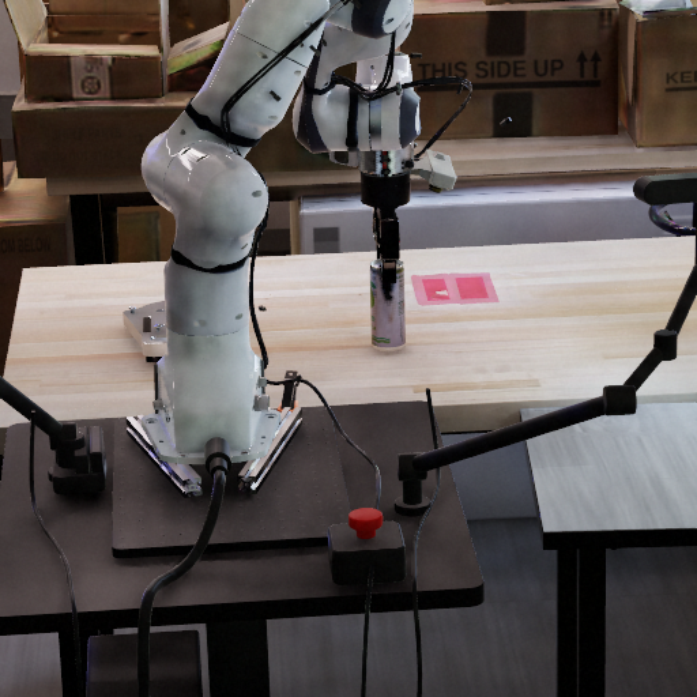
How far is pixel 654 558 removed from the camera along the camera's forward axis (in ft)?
16.723

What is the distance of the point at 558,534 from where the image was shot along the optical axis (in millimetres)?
3438

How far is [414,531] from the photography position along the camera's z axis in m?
3.364

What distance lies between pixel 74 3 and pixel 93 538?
2.194 metres

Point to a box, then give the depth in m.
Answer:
(187, 57), 5.055 m

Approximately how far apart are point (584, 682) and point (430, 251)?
3.896ft

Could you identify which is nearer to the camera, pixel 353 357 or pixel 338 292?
pixel 353 357

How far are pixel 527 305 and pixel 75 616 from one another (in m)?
1.310

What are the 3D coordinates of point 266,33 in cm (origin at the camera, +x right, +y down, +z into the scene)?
(-10.5, -40.2, 339.7)

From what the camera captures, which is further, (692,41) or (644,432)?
(692,41)

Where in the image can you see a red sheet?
(421,289)

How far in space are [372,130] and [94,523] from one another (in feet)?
2.518

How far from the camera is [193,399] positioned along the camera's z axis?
11.321 ft

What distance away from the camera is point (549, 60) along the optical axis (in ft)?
17.008

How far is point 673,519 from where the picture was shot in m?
3.463

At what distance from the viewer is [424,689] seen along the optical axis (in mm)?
4608

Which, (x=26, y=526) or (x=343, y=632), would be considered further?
(x=343, y=632)

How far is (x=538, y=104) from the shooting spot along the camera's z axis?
5211mm

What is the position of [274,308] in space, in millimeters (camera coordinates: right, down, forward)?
(-119, -65, 4277)
